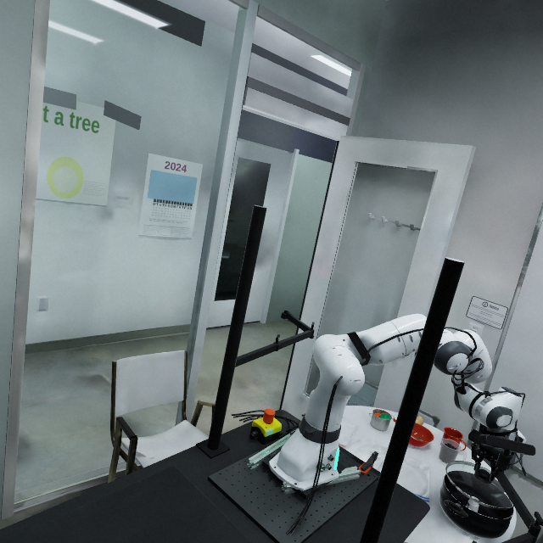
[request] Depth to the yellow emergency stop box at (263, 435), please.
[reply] 1.40 m
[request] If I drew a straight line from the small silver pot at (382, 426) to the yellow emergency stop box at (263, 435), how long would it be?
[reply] 0.89 m
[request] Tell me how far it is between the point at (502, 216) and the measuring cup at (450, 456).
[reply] 1.28 m
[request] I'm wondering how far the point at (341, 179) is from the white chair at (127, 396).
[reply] 1.88 m
